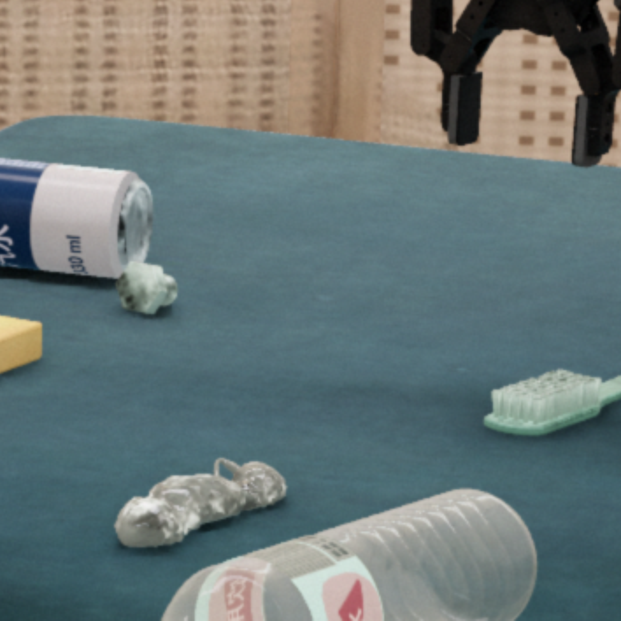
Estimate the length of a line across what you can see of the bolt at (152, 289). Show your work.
Real span ≈ 3.7 cm
Edge pixels: (115, 283), (176, 293)
Span in the image = sqrt((176 - 115)^2 + (293 - 283)^2) = 62 px
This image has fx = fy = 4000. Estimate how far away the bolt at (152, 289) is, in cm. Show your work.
Depth = focal length * real span / span in the image = 4000 * 3.7 / 62 = 238.7 cm
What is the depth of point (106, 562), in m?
1.788
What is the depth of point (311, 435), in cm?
201.9
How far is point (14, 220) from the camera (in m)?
2.342
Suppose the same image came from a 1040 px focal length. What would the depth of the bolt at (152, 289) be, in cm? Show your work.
Depth = focal length * real span / span in the image = 1040 * 3.7 / 62 = 62.1 cm
